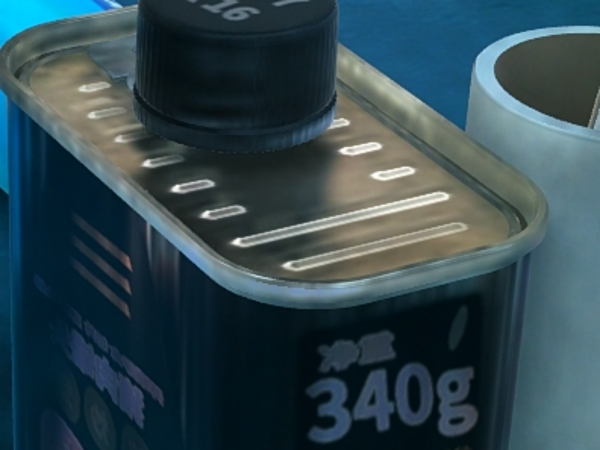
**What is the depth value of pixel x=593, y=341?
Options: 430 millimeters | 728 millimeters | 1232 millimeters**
430 millimeters

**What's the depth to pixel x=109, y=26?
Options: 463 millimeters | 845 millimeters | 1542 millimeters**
463 millimeters

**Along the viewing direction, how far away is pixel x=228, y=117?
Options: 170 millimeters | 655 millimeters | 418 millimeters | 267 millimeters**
418 millimeters

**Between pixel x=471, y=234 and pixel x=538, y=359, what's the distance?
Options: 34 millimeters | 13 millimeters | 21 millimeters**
34 millimeters

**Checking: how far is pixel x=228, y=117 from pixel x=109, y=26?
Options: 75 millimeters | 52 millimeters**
52 millimeters

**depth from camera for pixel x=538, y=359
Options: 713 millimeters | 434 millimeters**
434 millimeters

